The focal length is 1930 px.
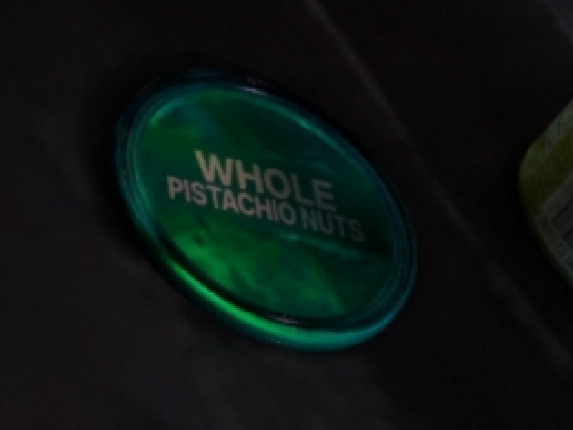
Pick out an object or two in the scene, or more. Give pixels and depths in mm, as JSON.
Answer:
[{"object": "green lid", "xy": [277, 248], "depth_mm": 499}]

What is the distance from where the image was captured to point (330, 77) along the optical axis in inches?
22.23

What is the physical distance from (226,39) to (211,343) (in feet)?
0.371

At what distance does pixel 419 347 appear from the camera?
1.673ft

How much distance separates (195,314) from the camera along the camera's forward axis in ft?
1.565

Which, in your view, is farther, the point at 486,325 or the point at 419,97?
the point at 419,97

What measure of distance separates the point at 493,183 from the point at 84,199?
0.143 meters

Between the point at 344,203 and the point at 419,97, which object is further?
the point at 419,97

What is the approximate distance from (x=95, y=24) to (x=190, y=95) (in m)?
0.034

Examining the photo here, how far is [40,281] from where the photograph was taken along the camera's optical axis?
45.9 centimetres

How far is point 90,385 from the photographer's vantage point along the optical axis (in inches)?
17.56

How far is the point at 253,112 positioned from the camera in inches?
20.82

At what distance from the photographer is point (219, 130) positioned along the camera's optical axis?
0.517m

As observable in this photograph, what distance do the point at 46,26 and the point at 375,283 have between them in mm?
112

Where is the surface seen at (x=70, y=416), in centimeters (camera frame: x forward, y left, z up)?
(43.8, 4.9, -4.5)

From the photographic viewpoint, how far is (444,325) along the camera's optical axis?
1.707 feet

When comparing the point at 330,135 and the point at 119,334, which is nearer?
the point at 119,334

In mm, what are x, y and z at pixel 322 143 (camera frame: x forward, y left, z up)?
(535, -10, 20)
